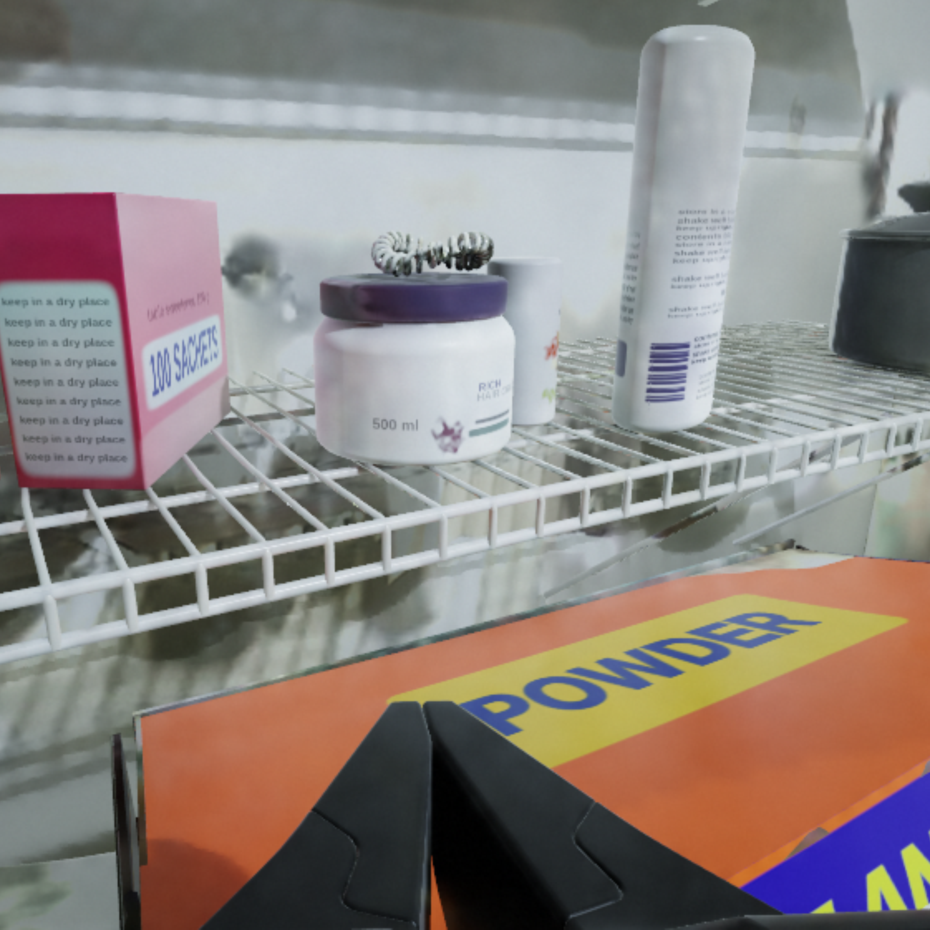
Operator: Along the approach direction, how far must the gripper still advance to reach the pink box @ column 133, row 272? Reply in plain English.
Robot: Looks like 236mm.
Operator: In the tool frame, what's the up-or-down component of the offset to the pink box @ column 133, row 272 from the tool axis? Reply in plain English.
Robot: Around 80mm up, I think.
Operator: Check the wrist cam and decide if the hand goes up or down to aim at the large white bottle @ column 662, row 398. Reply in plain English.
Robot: Head up to aim at the large white bottle @ column 662, row 398.
